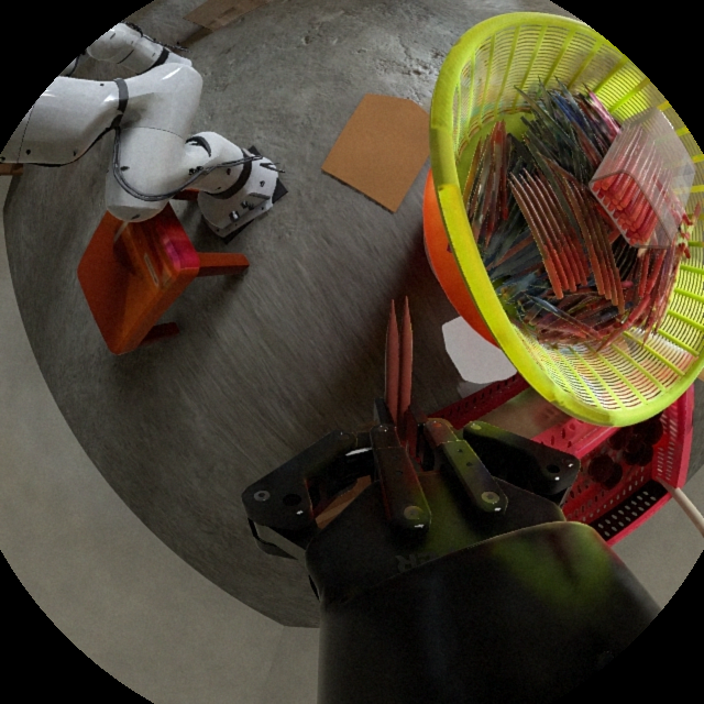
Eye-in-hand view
Estimate how far the clear plastic container at pixel (603,172) sits to the left or right of the gripper tips. Right: 8.9 inches
Estimate how far the point at (578,332) sits to the left or right of the gripper tips. Right: 9.7 inches
Estimate how far the point at (487,237) sits to the left or right of the gripper tips. Right: 4.6 inches
Estimate how far the point at (129,206) sits to the left or right of the gripper tips. Left: 12.2 inches
My camera shows the clear plastic container at pixel (603,172); should I move up or down in this frame to point straight at it? Up
How far forward is the clear plastic container at pixel (603,172), measured from the fingertips along where the gripper points? 1.1 inches
